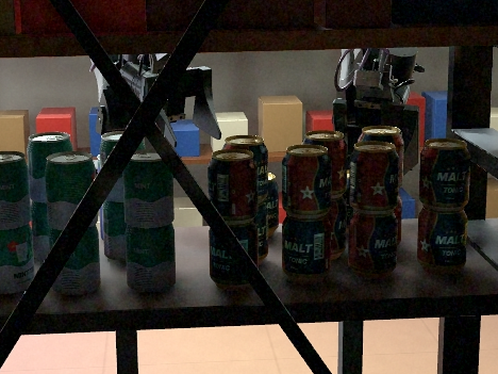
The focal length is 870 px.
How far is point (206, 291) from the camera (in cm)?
113.7
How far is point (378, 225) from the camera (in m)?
1.141
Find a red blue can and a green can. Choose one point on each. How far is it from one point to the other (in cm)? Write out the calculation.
Red blue can: at (383, 181), depth: about 112.8 cm
Green can: at (14, 201), depth: about 111.5 cm
Difference in the image plane: about 47.7 cm
Depth difference = 112.8 - 111.5 = 1.3 cm
Straight-line distance = sqrt(difference in the image plane^2 + depth difference^2) = sqrt(47.7^2 + 1.3^2) = 47.7 cm
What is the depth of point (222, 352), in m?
3.140
